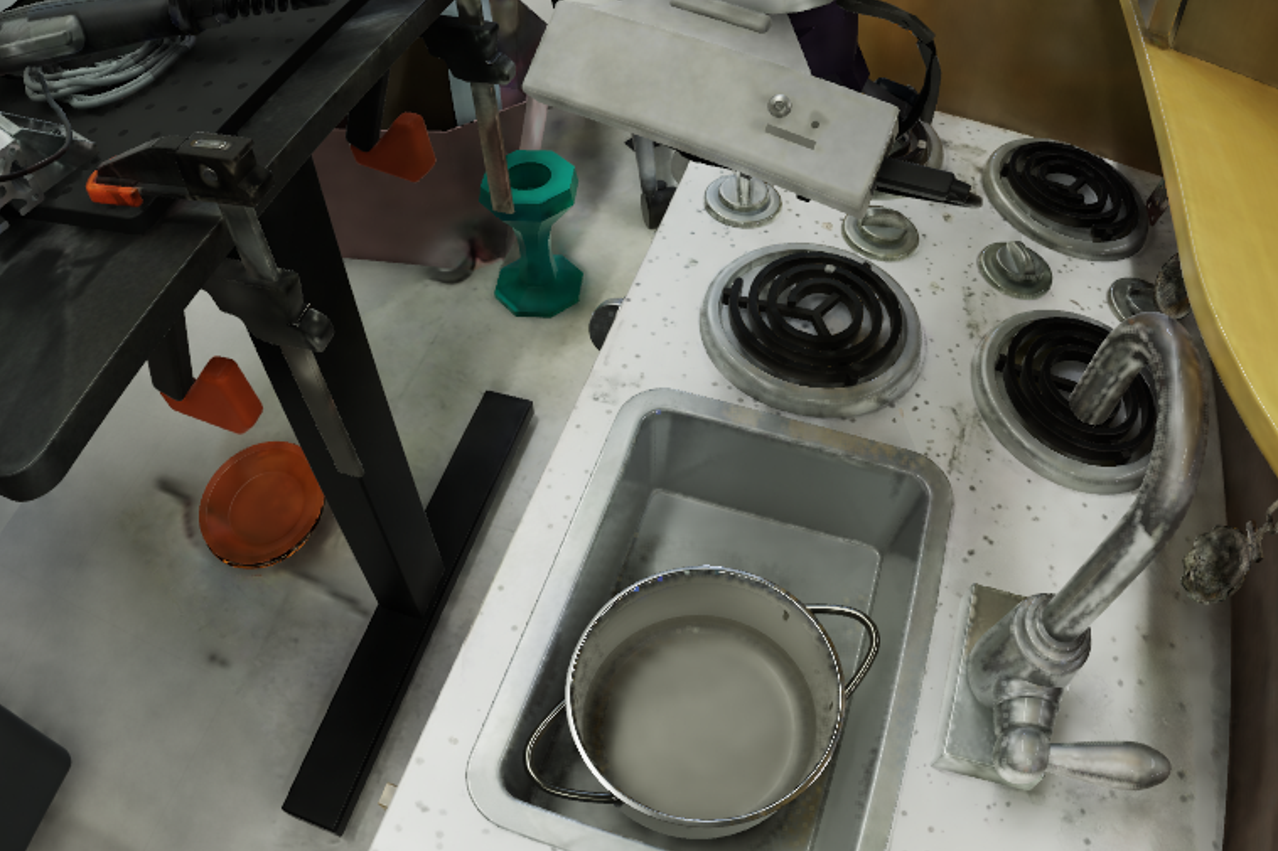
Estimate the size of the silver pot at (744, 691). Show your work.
Physical size ≈ 12.9 cm
Edge pixels: (571, 656), (836, 747)
Size in pixels = √((836 − 571)² + (747 − 656)²) = 280 px
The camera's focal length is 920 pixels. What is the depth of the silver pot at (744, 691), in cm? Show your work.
Depth = focal length × physical size ÷ size in pixels = 920 × 12.9 ÷ 280 = 42.4 cm
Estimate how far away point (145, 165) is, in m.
0.383
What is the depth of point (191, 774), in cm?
93.9
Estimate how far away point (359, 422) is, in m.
0.757
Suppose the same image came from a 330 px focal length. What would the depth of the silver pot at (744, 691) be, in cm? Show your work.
Depth = focal length × physical size ÷ size in pixels = 330 × 12.9 ÷ 280 = 15.2 cm
